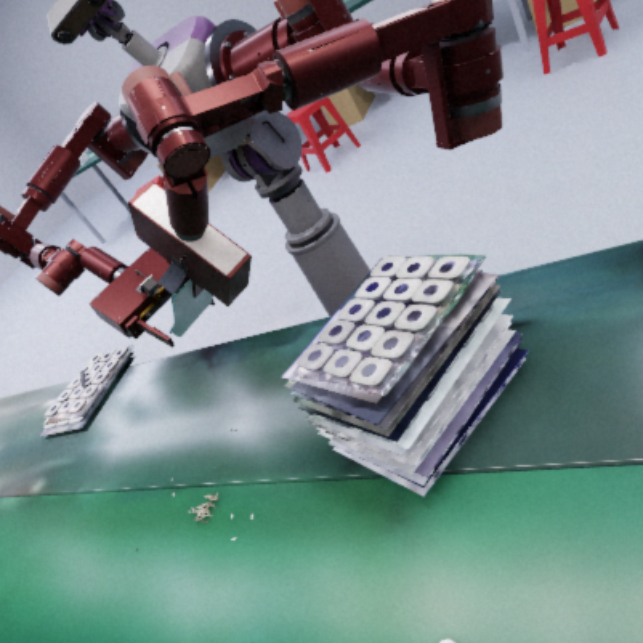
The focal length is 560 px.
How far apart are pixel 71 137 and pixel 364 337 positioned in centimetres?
110.5

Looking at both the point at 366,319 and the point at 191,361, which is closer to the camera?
the point at 366,319

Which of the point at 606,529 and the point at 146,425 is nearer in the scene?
the point at 606,529

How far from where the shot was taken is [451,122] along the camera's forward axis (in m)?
0.712

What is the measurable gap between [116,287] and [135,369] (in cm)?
35.5

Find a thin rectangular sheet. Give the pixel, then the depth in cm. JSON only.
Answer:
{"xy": [420, 480], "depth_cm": 61.0}

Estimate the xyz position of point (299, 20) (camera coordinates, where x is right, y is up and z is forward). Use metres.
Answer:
(-0.037, 0.483, 0.928)

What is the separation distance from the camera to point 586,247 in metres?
2.033

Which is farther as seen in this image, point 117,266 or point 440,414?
point 117,266

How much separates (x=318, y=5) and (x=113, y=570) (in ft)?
2.992

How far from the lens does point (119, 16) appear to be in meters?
1.064

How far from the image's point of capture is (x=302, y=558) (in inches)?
25.33

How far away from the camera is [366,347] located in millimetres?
623

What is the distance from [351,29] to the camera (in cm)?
60.1

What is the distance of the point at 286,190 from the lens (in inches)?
53.82

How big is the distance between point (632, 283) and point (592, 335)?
9.5cm

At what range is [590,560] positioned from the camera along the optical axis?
0.487m

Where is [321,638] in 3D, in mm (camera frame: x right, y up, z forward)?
(0, -326, 555)
